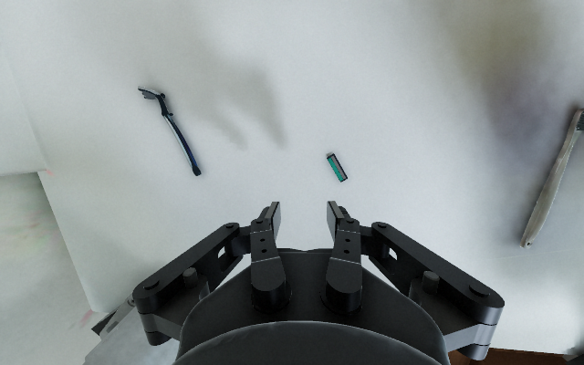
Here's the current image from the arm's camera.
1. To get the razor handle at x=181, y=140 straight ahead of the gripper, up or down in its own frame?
up
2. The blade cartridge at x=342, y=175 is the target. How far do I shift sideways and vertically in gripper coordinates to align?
right: 5.2 cm; up: 1.8 cm
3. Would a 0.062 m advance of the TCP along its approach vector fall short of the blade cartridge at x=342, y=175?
yes
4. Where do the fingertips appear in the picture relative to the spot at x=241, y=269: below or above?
above
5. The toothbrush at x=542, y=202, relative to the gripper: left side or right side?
right
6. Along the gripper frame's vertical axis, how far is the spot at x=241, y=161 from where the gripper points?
up: 3.5 cm
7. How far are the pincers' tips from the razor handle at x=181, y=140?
19.0 cm
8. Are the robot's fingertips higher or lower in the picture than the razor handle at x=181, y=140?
lower
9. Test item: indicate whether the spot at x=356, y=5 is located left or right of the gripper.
right
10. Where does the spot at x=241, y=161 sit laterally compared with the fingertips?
left: 8.6 cm
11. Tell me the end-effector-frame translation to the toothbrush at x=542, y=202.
right: 29.5 cm; down: 1.0 cm; forward: 6.9 cm
